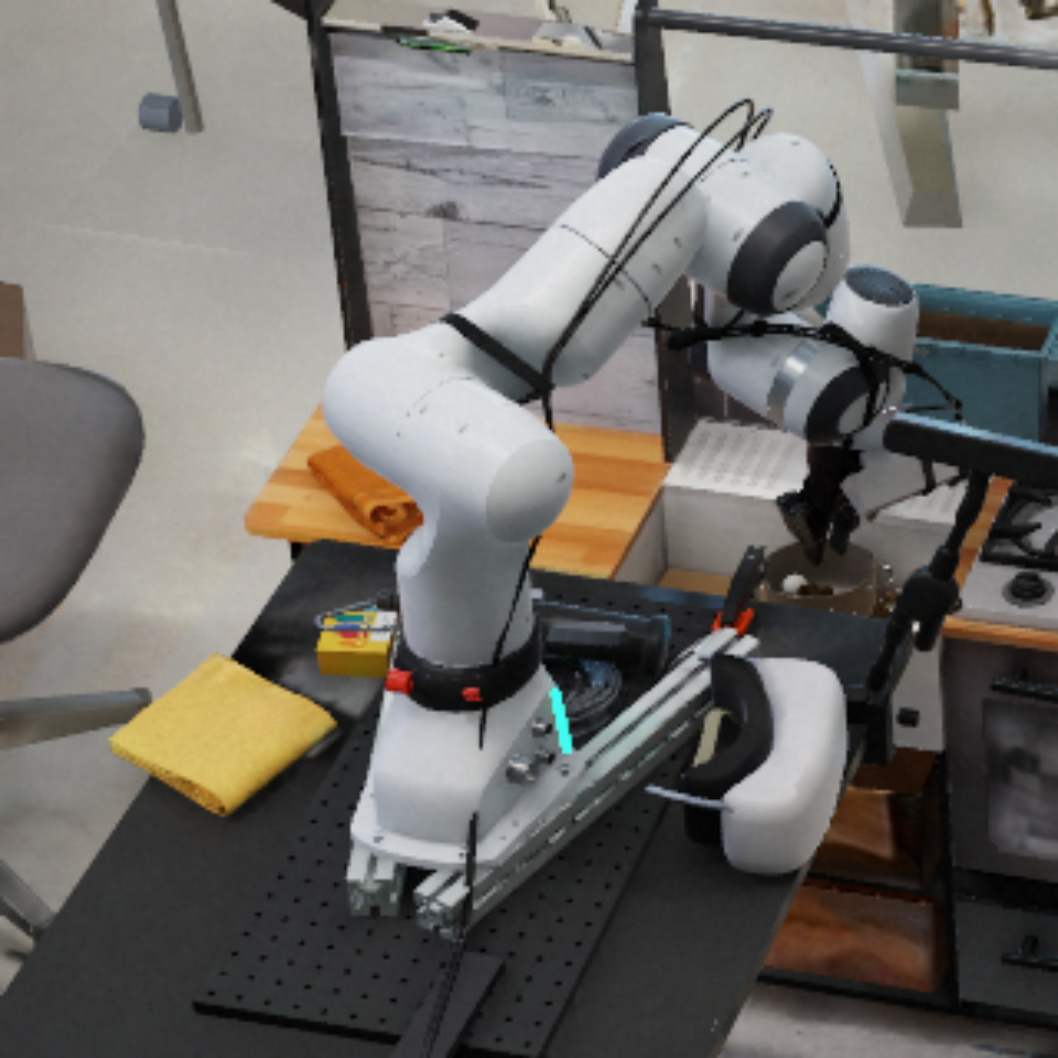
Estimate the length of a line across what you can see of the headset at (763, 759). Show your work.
Real size ≈ 13.0 cm
Edge pixels: (701, 735), (839, 790)
Apparent size = √((839 − 701)² + (790 − 735)²) = 149 px
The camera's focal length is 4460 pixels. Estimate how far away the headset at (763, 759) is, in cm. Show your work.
Distance = focal length × real size / apparent size = 4460 × 13.0 / 149 = 389.1 cm
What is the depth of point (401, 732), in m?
3.766
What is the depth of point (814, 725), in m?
3.836
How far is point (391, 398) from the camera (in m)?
3.652
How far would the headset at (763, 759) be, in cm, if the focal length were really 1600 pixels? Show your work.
Distance = focal length × real size / apparent size = 1600 × 13.0 / 149 = 139.6 cm
